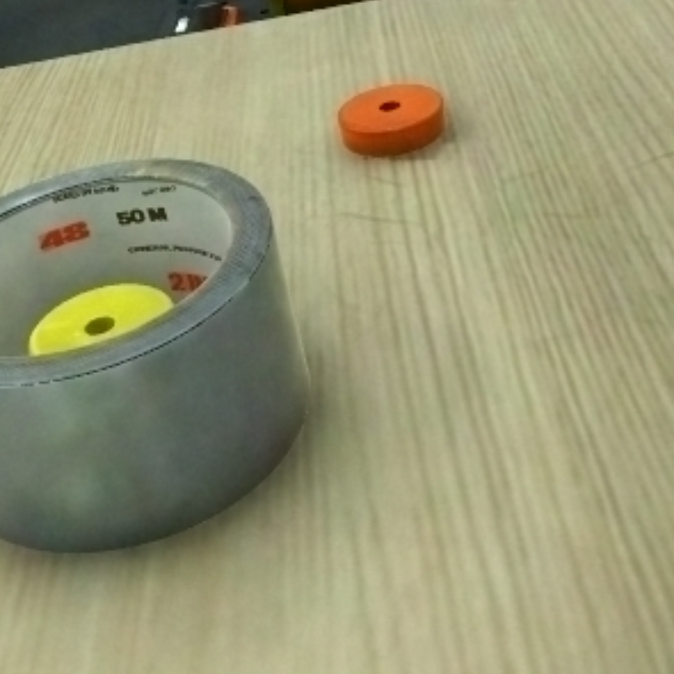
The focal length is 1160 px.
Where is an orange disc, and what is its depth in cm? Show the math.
Location: (364, 115)
Opposite edges: (338, 121), (444, 121)
Span in pixels = 444 − 338 = 106 px
Physical span ≈ 3.6 cm
Distance from the camera = focal length × physical span / span in pixels = 1160 × 3.6 / 106 = 39.4 cm
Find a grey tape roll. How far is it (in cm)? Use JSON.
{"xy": [108, 432], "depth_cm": 23.9}
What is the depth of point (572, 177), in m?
0.357
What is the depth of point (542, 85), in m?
0.414
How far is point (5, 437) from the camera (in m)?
0.241
